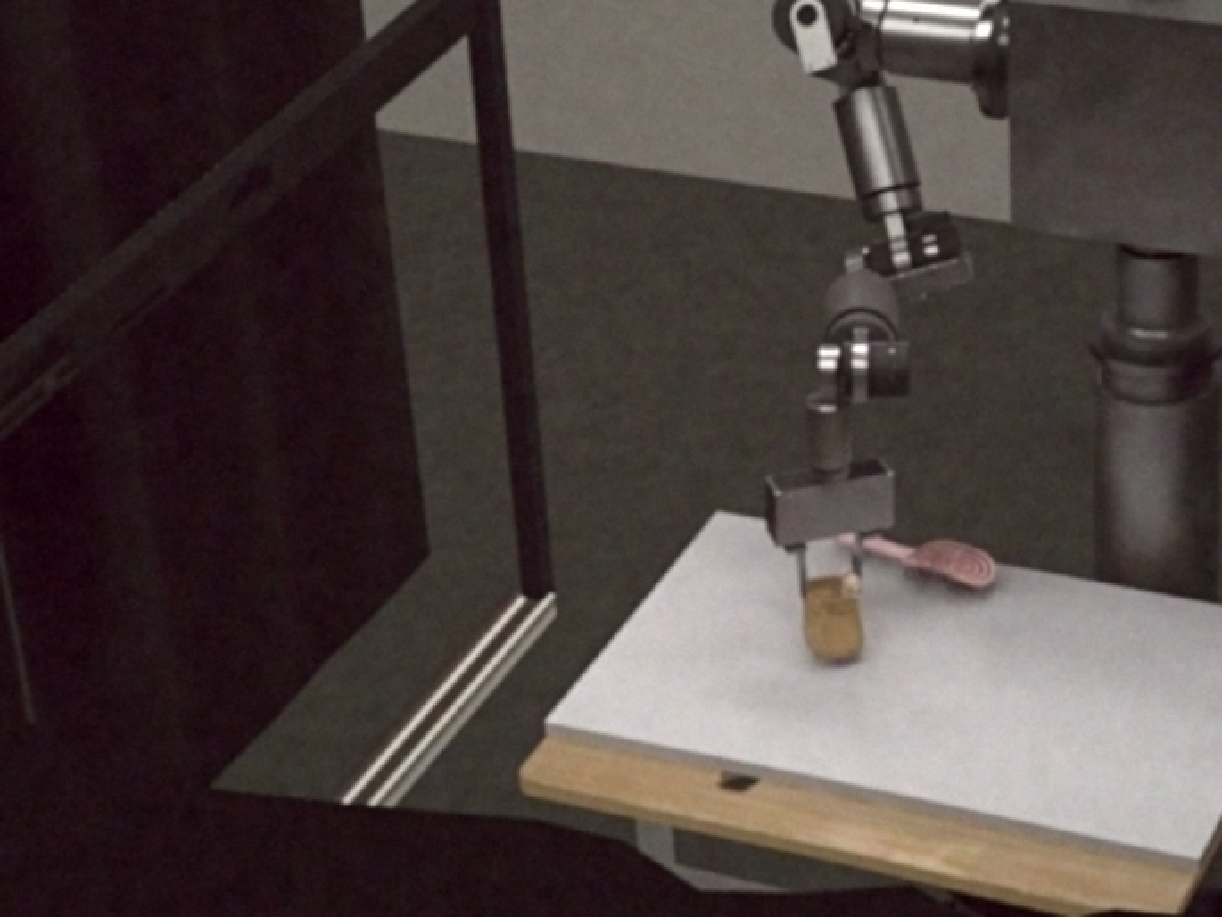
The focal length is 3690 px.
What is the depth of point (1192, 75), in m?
4.22
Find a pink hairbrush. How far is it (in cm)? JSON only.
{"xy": [949, 557], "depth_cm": 456.1}
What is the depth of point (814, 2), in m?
4.39
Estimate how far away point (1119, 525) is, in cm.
456.5
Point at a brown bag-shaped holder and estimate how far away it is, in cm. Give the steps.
Location: (839, 594)
Edges: (802, 616), (859, 613)
Apparent size = √((859 - 802)² + (616 - 613)²) = 57 px
Physical size ≈ 7.2 cm
Distance = focal length × physical size / apparent size = 3690 × 7.2 / 57 = 466.1 cm
